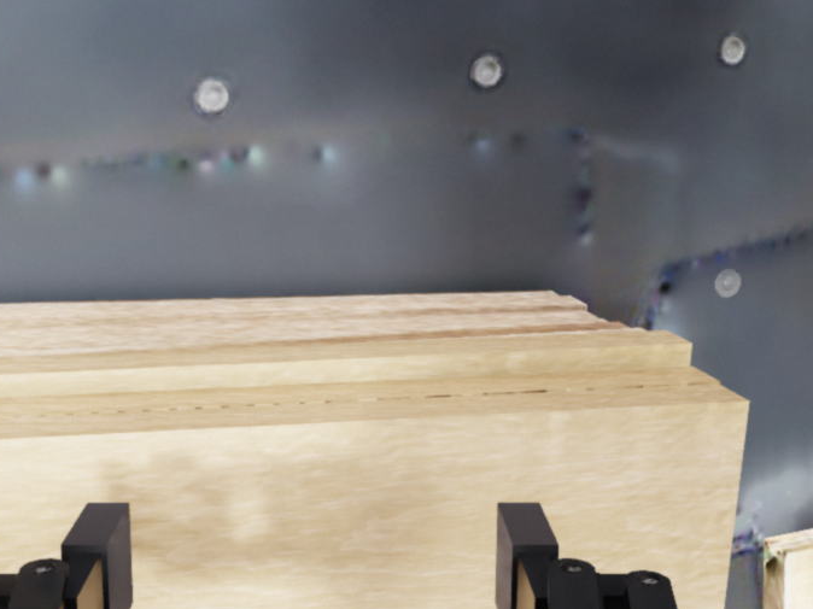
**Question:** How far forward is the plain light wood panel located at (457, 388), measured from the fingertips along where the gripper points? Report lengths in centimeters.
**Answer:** 7cm

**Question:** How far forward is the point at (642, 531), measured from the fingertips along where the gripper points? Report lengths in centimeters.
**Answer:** 6cm

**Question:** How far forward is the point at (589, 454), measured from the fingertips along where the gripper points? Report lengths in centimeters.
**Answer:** 6cm

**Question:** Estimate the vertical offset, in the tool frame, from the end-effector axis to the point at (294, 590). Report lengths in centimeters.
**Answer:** 3cm down

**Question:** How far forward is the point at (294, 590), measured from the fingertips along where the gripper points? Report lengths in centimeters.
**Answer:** 4cm

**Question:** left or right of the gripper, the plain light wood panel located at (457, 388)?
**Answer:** right

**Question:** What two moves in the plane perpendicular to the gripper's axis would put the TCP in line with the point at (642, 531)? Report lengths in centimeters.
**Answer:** 7cm right, 2cm down

